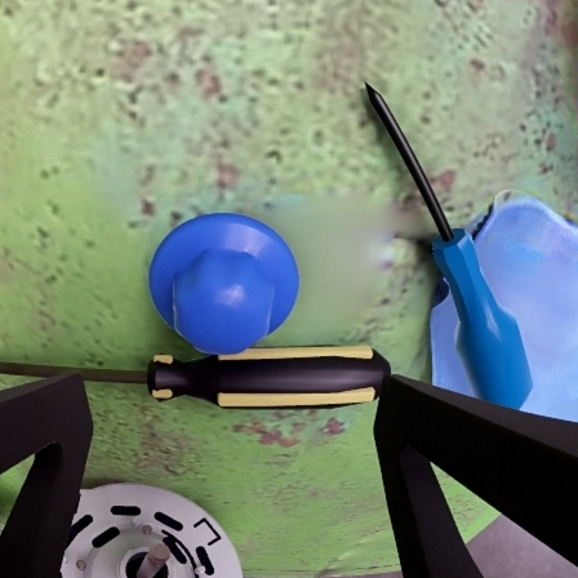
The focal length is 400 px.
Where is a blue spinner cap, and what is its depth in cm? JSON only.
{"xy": [205, 281], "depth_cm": 12.1}
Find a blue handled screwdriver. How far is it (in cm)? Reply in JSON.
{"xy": [493, 370], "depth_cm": 13.3}
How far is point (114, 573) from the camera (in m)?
0.162
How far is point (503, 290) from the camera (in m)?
0.148
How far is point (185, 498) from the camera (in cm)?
21.8
